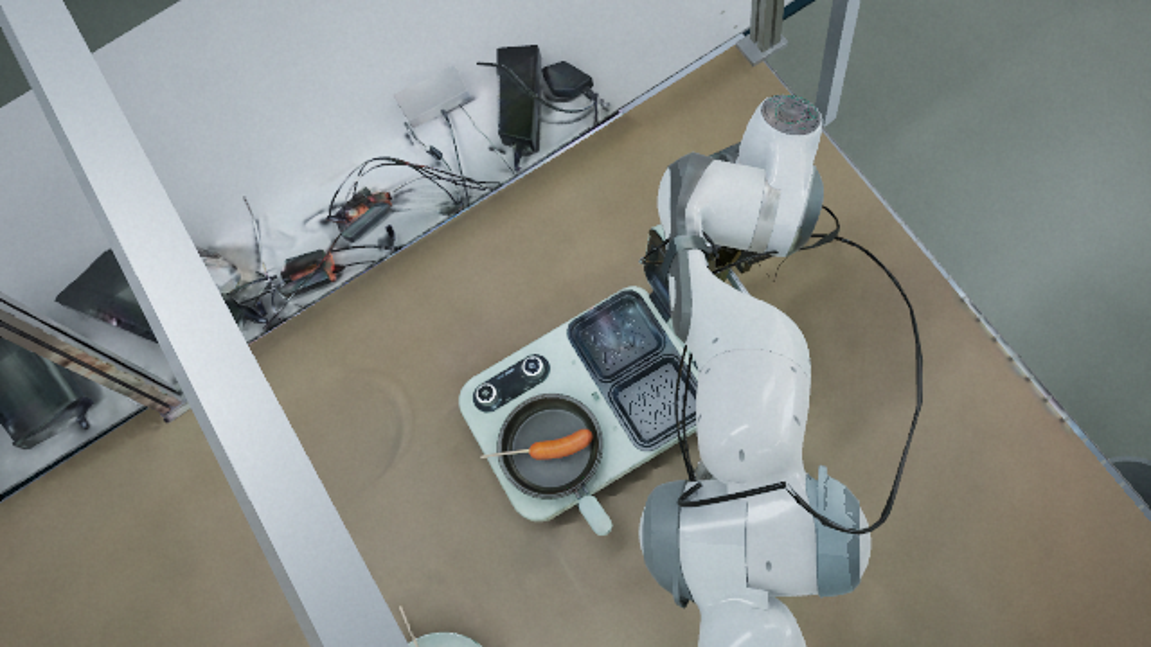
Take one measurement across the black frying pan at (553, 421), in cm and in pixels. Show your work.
Actual size: about 15.2 cm
Edges: (502, 471), (600, 461)
Size in the image = sqrt((600 - 502)^2 + (471 - 461)^2) = 99 px
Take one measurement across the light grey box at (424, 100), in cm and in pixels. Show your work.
Actual size: about 12.4 cm
Edges: (403, 111), (463, 81)
Size in the image = sqrt((463 - 403)^2 + (111 - 81)^2) = 67 px
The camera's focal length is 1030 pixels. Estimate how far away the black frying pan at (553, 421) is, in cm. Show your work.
Distance from the camera = focal length * actual size / size in the image = 1030 * 15.2 / 99 = 158.1 cm
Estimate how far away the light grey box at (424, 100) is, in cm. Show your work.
Distance from the camera = focal length * actual size / size in the image = 1030 * 12.4 / 67 = 190.6 cm
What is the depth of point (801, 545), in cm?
93.7
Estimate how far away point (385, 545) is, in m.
1.64
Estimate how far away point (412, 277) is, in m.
1.78
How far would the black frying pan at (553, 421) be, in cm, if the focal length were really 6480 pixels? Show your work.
Distance from the camera = focal length * actual size / size in the image = 6480 * 15.2 / 99 = 994.9 cm
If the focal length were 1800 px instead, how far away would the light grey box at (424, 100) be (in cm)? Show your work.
Distance from the camera = focal length * actual size / size in the image = 1800 * 12.4 / 67 = 333.1 cm
